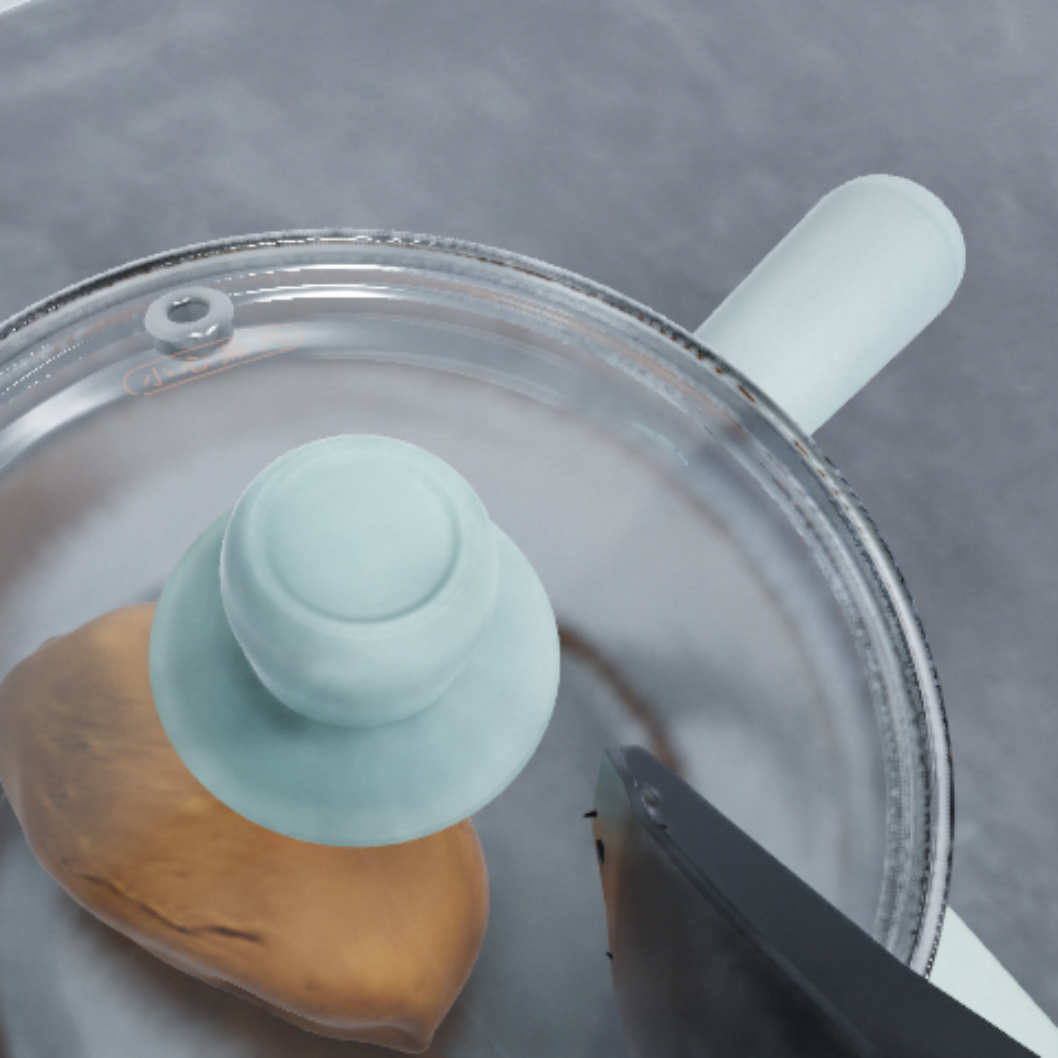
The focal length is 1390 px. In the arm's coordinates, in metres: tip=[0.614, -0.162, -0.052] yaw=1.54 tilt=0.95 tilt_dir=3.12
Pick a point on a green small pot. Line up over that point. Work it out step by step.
Green small pot: pixel (838, 256)
Going straight down, the gripper lands at: (282, 896)
Error right in the image ~ 0.095 m
Error up in the image ~ 0.129 m
Image right, in the arm's axes = (cos(yaw), sin(yaw)) = (cos(1.54), sin(1.54)) = (0.031, 1.000)
Image up, in the arm's axes = (-sin(yaw), cos(yaw)) = (-1.000, 0.031)
Move = error right * image right + error up * image up = 0.095 * (0.031, 1.000) + 0.129 * (-1.000, 0.031) = (-0.126, 0.099) m
New position = tip + move = (0.614, -0.162) + (-0.126, 0.099) = (0.488, -0.063) m
Distance to move = sqrt((-0.126)**2 + 0.099**2) = 0.160 m
Lined up already (within 0.02 m)? 0.160 >= 0.02, so no
